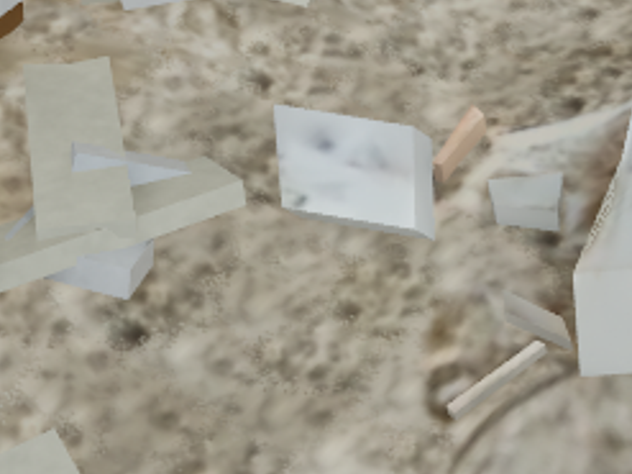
how wide would u say the white rectangular block at (x=354, y=193) is
0.6 feet
I want to know how far the white rectangular block at (x=354, y=193) is from the camera.
5.5 feet
